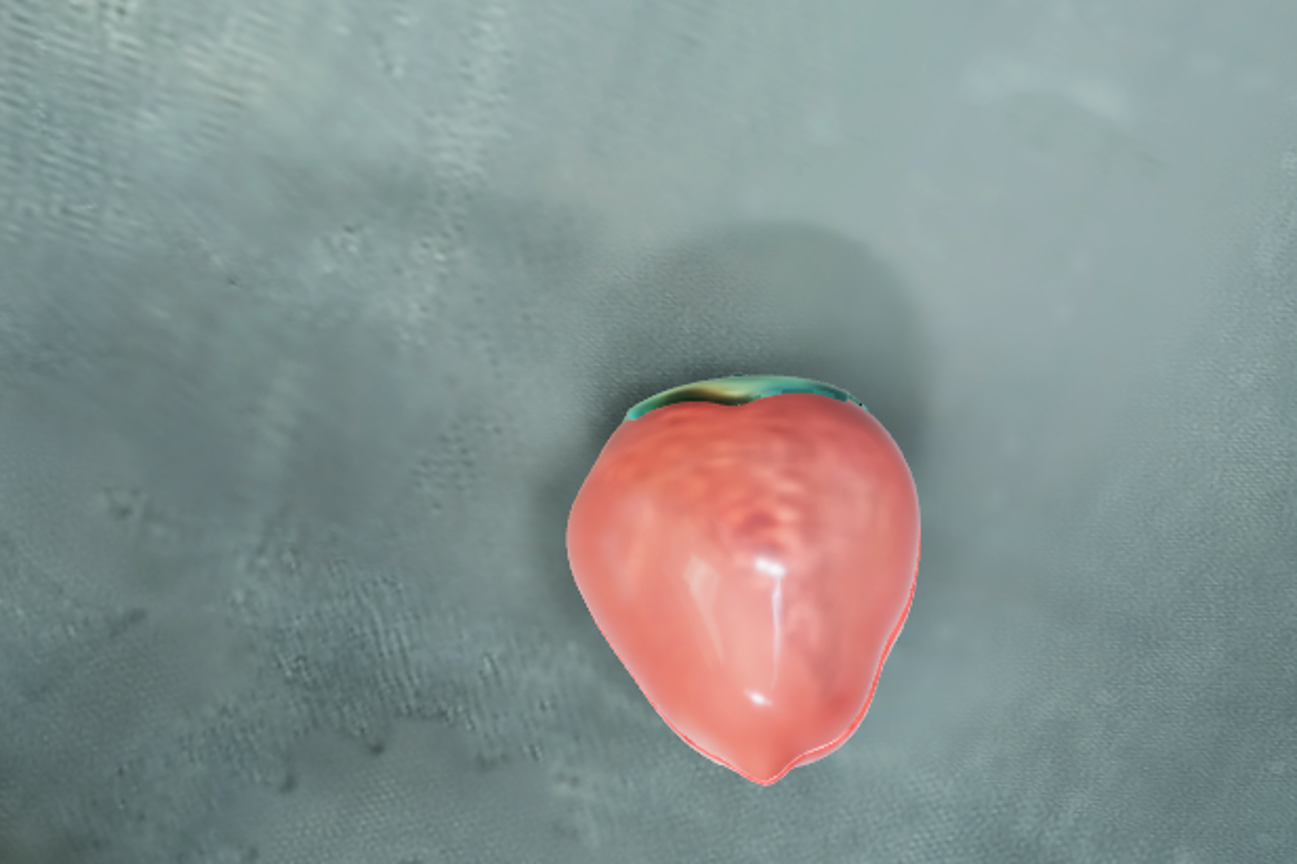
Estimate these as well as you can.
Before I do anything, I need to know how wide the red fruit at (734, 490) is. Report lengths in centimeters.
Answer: roughly 4.3 centimetres
